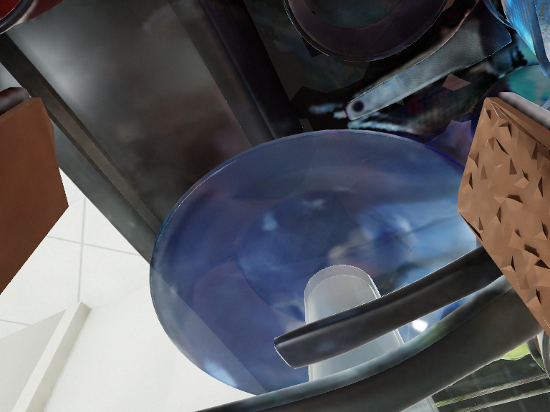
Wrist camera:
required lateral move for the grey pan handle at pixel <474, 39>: right
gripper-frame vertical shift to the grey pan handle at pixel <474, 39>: down: 20 mm
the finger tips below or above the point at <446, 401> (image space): above
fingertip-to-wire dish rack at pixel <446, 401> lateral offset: right: 140 mm
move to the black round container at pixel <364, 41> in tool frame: right: 72 mm, down: 21 mm, forward: 254 mm
